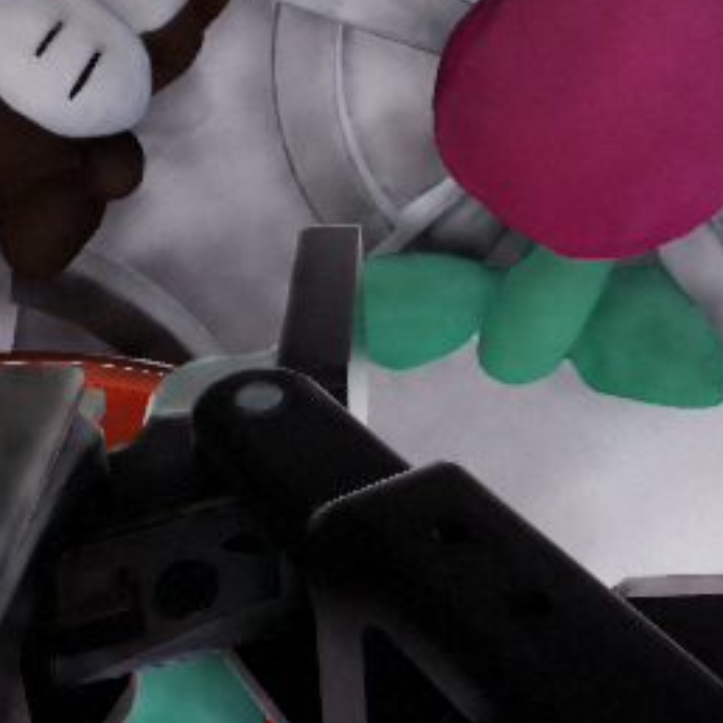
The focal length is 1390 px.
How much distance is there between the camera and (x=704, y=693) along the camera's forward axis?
8.1 cm

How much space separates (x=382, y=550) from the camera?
0.311 ft

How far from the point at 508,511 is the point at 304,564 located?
0.056 ft

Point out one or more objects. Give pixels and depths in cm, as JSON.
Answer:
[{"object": "pink plush radish", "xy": [567, 147], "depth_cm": 22.9}]

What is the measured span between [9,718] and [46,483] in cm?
1.8

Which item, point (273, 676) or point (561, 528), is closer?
point (273, 676)

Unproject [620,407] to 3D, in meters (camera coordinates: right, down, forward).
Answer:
(0.060, 0.011, 0.322)

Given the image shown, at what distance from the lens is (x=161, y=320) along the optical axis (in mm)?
303

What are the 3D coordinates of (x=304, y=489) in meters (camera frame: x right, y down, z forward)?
(-0.004, 0.010, 0.108)

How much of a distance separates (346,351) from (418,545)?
1.57 inches

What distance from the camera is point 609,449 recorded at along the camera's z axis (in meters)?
0.327

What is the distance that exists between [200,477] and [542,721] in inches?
1.83

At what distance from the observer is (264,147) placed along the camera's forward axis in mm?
295

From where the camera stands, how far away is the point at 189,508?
0.118 meters

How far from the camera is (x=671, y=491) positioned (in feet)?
1.090

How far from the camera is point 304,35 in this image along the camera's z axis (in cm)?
27.2
